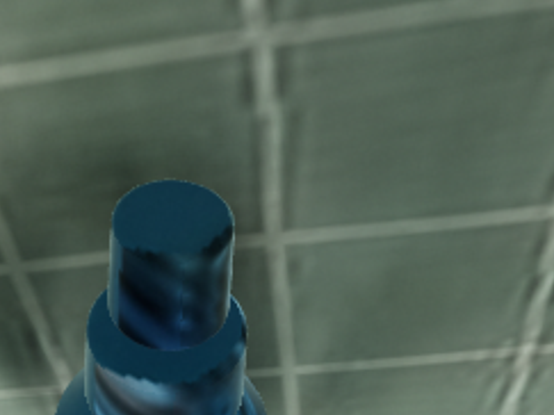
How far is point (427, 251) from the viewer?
0.447 feet

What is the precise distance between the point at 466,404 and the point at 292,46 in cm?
10.1

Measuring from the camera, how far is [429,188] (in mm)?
126

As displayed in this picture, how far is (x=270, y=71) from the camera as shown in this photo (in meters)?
0.109

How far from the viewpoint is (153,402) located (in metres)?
0.108

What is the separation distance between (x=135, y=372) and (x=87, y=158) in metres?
0.035

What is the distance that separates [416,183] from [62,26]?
0.062m

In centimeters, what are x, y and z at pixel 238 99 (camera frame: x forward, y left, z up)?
(11.1, 0.6, 1.6)

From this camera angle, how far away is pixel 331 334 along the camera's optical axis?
0.150 metres

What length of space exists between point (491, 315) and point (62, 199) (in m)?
0.086

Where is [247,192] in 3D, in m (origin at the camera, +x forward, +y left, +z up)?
(0.123, 0.005, 0.002)

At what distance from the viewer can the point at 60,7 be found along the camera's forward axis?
3.88 inches

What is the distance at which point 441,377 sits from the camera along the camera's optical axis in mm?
163

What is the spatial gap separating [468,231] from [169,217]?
0.191 ft

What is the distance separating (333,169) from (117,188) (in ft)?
0.117

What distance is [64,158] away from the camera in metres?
0.115

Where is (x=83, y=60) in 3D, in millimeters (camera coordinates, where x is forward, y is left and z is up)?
(104, 28, 21)

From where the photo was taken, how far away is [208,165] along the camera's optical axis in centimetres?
11.9
